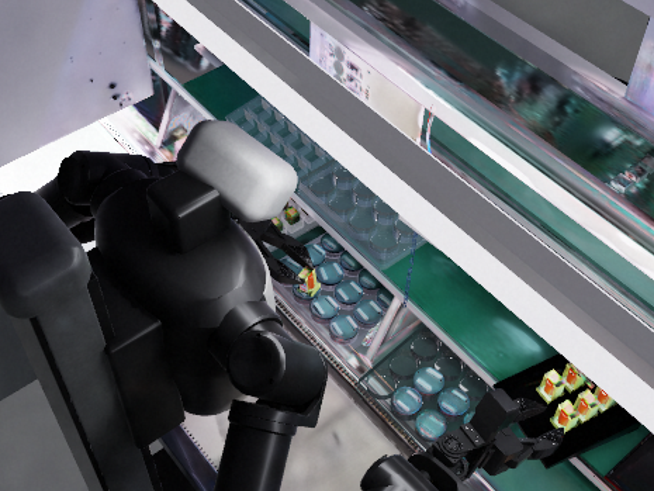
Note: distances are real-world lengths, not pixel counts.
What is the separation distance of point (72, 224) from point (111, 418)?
0.36 meters

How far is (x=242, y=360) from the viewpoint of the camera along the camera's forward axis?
112.5 cm

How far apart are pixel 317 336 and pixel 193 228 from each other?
27.62 inches

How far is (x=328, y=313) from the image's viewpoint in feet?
6.02

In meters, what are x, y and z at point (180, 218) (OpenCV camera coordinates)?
(-0.194, -0.035, 1.157)

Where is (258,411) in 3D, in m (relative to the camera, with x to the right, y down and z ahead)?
(-0.088, 0.212, 1.117)

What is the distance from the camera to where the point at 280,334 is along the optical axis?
1165mm

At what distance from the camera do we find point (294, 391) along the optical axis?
1152mm

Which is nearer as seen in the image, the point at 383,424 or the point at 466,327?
the point at 466,327

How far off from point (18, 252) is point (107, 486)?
0.53 metres

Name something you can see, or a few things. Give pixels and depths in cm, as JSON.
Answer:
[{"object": "clear tray", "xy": [348, 346], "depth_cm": 179.9}, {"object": "teal round disc", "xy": [460, 400], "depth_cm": 170.4}]

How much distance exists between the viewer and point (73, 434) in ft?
4.30

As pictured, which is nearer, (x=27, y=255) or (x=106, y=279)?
(x=27, y=255)

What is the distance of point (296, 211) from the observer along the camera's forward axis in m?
1.99

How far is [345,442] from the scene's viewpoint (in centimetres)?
179.8

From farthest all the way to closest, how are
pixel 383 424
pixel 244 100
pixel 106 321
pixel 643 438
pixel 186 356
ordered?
pixel 244 100 > pixel 383 424 > pixel 643 438 > pixel 186 356 > pixel 106 321

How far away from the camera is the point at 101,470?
1350 mm

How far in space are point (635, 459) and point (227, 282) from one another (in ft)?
2.53
